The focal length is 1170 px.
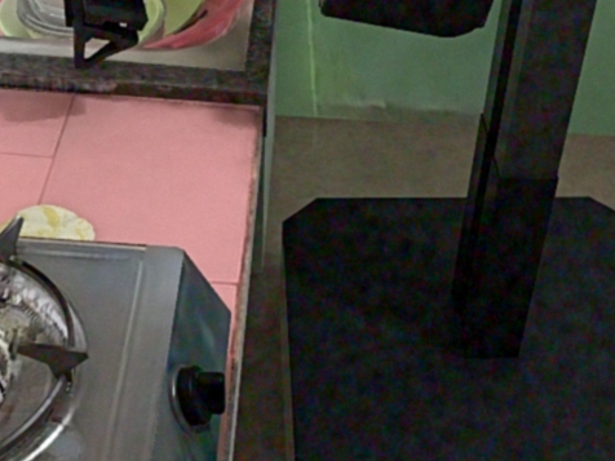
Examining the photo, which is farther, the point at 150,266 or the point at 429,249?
the point at 429,249

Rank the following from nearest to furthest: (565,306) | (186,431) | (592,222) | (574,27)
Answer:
1. (186,431)
2. (574,27)
3. (565,306)
4. (592,222)

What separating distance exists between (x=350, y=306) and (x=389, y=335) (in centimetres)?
8.2

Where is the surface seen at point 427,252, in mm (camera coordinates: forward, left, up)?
(1928, -197, -36)

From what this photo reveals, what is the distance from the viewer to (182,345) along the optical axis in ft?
3.019

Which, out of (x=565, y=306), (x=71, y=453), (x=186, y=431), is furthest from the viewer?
(x=565, y=306)

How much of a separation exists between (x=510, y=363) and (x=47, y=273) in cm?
96.9

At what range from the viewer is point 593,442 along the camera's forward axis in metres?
1.649

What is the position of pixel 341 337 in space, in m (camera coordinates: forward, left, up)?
(1.780, -0.052, -0.162)

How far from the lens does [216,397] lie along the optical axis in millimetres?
887

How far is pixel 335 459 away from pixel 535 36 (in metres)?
0.635

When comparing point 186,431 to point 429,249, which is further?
point 429,249

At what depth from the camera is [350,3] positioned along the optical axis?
1.149 m

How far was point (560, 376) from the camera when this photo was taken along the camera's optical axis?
1.738 meters

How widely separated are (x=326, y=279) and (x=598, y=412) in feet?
1.538

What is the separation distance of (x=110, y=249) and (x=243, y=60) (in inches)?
17.00

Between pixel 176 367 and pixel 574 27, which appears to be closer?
pixel 176 367

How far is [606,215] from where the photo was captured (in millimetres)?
2016

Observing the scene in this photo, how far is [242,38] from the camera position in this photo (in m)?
1.368

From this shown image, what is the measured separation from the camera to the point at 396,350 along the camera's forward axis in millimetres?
1764

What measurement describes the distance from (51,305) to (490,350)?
0.959 meters

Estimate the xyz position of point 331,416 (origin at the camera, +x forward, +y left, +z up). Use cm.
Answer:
(166.7, -3.4, -26.3)

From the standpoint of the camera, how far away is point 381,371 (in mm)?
1733
